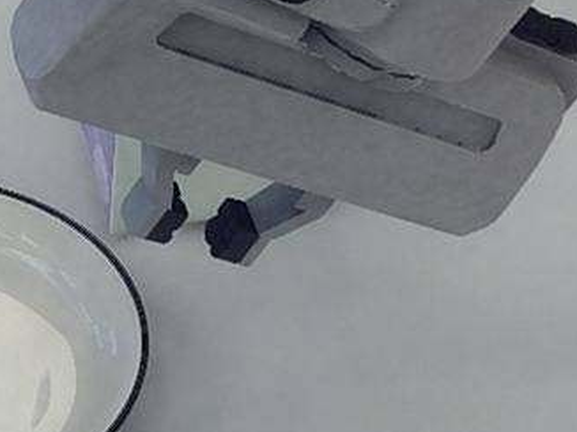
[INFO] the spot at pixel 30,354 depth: 82.9 cm
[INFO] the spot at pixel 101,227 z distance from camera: 90.1 cm
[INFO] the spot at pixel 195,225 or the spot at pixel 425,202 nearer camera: the spot at pixel 425,202
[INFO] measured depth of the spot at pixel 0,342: 83.2 cm
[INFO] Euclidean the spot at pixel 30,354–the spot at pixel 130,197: 10.4 cm
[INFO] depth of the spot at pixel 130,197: 75.7 cm
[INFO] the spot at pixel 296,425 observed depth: 82.8 cm
